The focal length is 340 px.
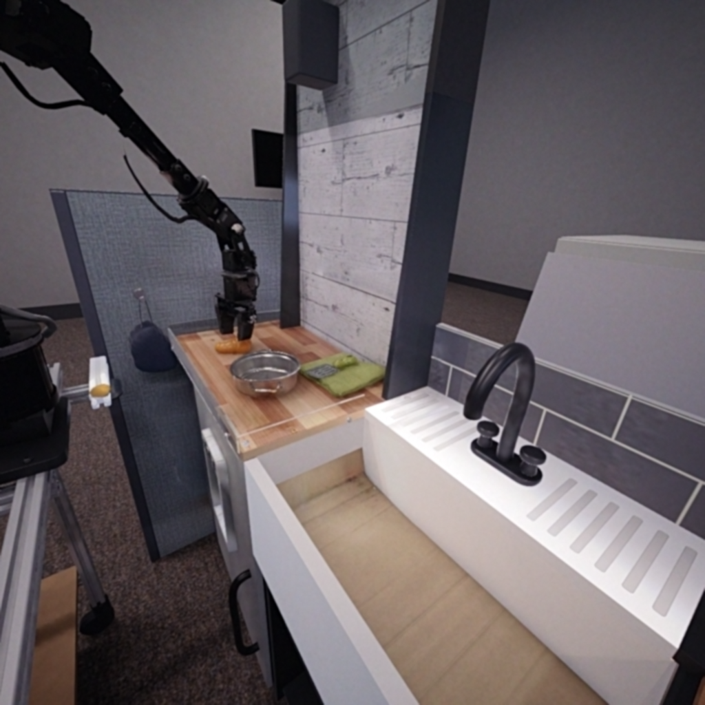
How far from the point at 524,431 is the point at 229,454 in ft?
1.212

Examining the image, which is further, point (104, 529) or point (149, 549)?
point (104, 529)

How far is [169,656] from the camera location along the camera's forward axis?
62.7 cm

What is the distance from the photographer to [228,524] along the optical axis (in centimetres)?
53.3

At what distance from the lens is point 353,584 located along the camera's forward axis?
340 mm

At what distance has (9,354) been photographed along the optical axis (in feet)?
1.035

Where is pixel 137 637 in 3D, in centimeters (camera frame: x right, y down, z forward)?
(-40.9, 54.1, 65.3)

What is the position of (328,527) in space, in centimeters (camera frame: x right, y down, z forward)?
(-2.9, 20.4, 40.1)

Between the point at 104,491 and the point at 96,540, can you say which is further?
the point at 104,491

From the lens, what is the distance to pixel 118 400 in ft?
2.132

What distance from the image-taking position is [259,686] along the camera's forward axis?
594mm

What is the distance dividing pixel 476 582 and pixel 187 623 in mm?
638

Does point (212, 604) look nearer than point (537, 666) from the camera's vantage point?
No

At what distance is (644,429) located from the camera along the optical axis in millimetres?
305

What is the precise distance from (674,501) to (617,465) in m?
0.045

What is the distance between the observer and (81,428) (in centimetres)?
122.2

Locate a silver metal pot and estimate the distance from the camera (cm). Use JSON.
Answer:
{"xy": [267, 376], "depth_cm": 51.7}

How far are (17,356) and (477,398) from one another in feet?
1.384
